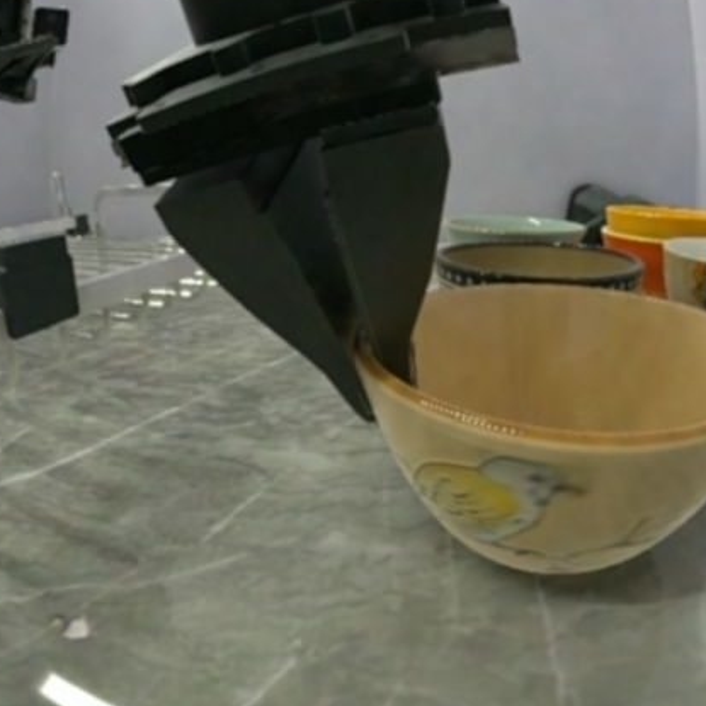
Query: Looking at this photo, would you say the spot at 385,487 is nearer to the camera than the spot at 633,215? Answer in JSON.
Result: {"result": true}
Query: How far apart, point to point, are the spot at 385,487 and the cream bowl seen at 575,400, in m? Answer in JSON.
Result: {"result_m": 0.074}
Query: Work out how far the cream bowl seen at 575,400 is from the camera's viewpoint. Answer in m. Answer in JSON.
Result: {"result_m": 0.157}
Query: Checking: how far is the spot at 160,540 from my camera right now, in m? Answer in JSON.
Result: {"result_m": 0.134}
Query: quick q: the spot at 518,68 farther from cam than the spot at 628,686? Answer in JSON.
Result: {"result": true}
